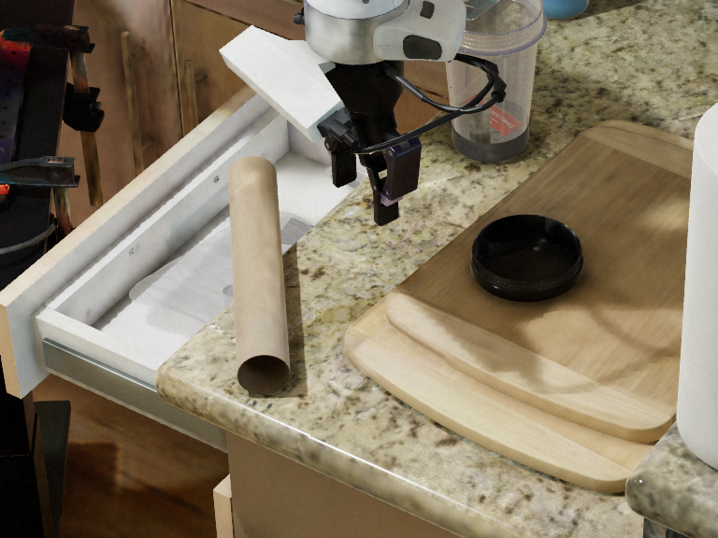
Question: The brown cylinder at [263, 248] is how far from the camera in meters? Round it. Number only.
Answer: 2.4

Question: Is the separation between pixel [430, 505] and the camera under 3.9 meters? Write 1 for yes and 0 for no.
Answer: 1

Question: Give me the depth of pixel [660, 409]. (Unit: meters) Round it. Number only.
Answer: 2.2

